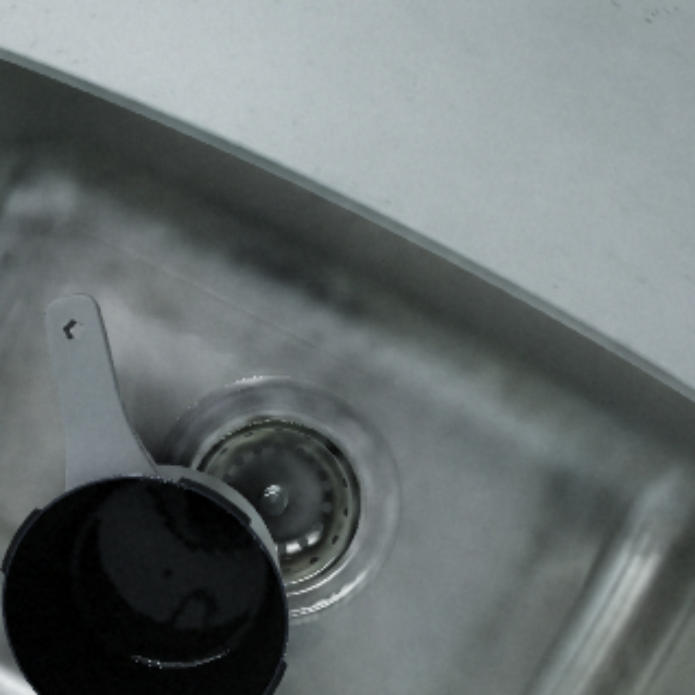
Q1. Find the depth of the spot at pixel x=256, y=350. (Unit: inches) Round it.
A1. Approx. 13 inches.

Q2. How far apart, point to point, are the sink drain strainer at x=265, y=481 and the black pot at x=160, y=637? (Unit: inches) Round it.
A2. Approx. 4 inches.

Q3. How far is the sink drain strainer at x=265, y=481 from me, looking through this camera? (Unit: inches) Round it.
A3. Approx. 14 inches.

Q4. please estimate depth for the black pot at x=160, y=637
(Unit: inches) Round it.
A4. Approx. 12 inches.

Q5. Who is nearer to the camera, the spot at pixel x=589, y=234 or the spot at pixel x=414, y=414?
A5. The spot at pixel x=589, y=234.

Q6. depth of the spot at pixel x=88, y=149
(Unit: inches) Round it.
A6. Approx. 12 inches.

